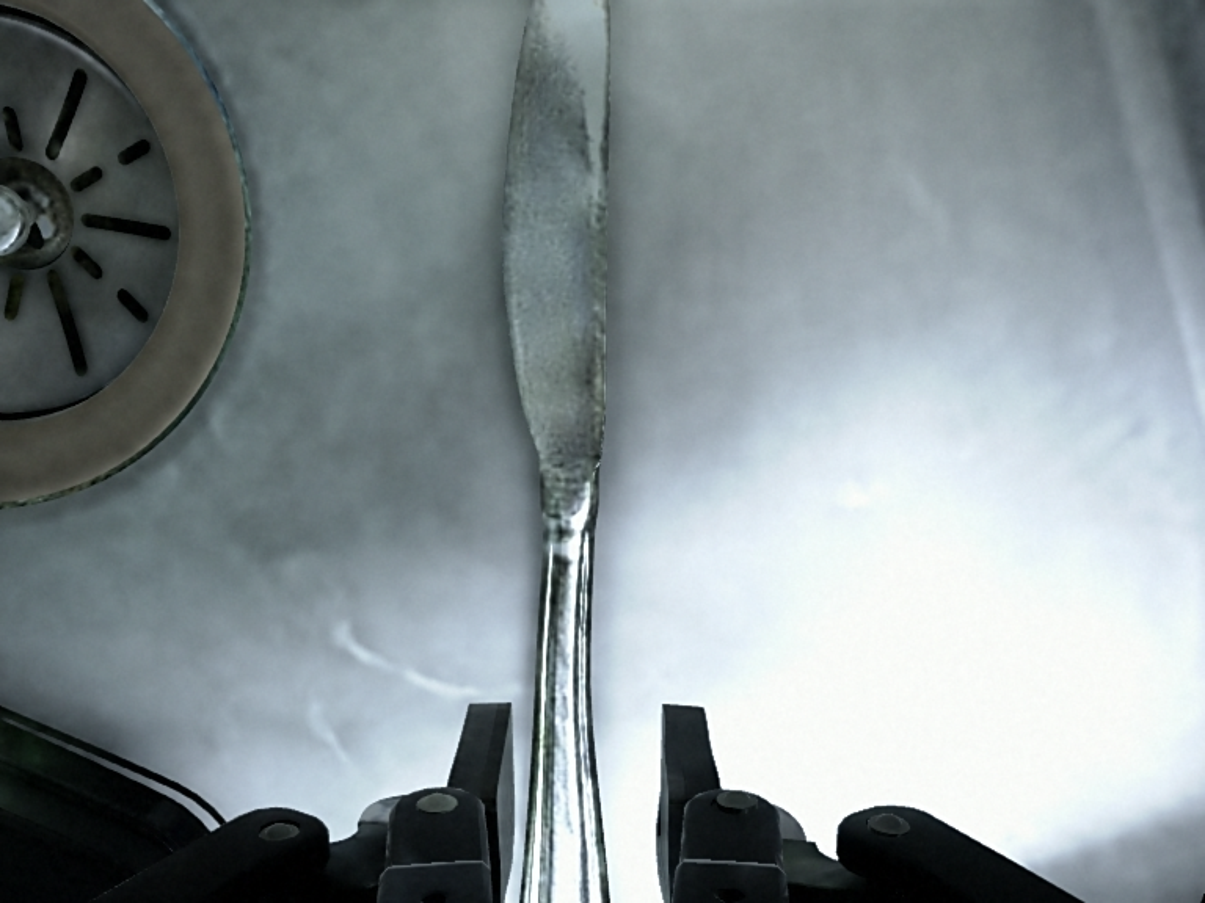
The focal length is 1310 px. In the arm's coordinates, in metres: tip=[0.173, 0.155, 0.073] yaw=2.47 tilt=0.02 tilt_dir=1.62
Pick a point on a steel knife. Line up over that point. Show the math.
Steel knife: pixel (557, 110)
Spot straight below the gripper: (589, 645)
Offset right in the picture ≈ -0.006 m
Offset up in the picture ≈ 0.106 m
Picture right, in the arm's axes = (cos(yaw), sin(yaw)) = (cos(2.47), sin(2.47)) = (-0.783, 0.622)
Picture up, in the arm's axes = (-sin(yaw), cos(yaw)) = (-0.622, -0.783)
Move = offset right × picture right + offset up × picture up = -0.006 × (-0.783, 0.622) + 0.106 × (-0.622, -0.783) = (-0.061, -0.087) m
Goal = tip + move = (0.173, 0.155) + (-0.061, -0.087) = (0.112, 0.068) m
Length of the move = √((-0.061)² + (-0.087)²) = 0.106 m
Already lined up (within 0.02 m)? 0.106 ≥ 0.02, so no
